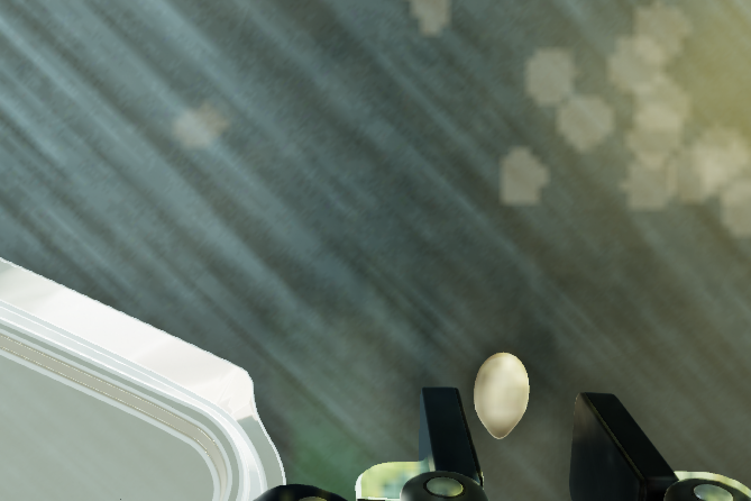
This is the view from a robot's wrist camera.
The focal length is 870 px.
[request] What's the biggest dimension of the cream seed near (504, 394)? Report lengths in millimeters. Tell me briefly.
[reply] close to 19 millimeters
[request] Can I get the width of the cream seed near (504, 394)? Report lengths in millimeters. Tell me briefly.
[reply] My estimate is 11 millimeters.
[request] What depth would a depth sensor at the camera report for the cream seed near (504, 394)? Report lengths in millimeters. Tell me briefly.
[reply] 180 millimeters, roughly.
